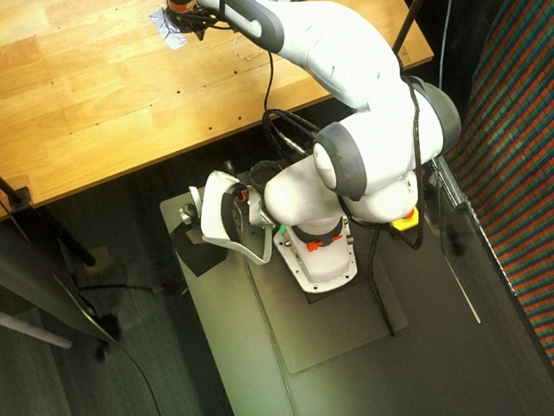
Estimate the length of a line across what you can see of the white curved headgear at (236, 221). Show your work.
Real size ≈ 15.4 cm
Edges: (225, 247), (253, 187)
Size in the image = √((253 − 225)² + (247 − 187)²) = 66 px
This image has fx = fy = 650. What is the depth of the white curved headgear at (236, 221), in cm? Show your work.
Distance = focal length × real size / size in the image = 650 × 15.4 / 66 = 151.7 cm
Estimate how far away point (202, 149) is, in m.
2.56
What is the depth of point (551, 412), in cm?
233.1
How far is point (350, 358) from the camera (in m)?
1.52
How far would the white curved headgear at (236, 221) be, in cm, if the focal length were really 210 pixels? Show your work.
Distance = focal length × real size / size in the image = 210 × 15.4 / 66 = 49.0 cm
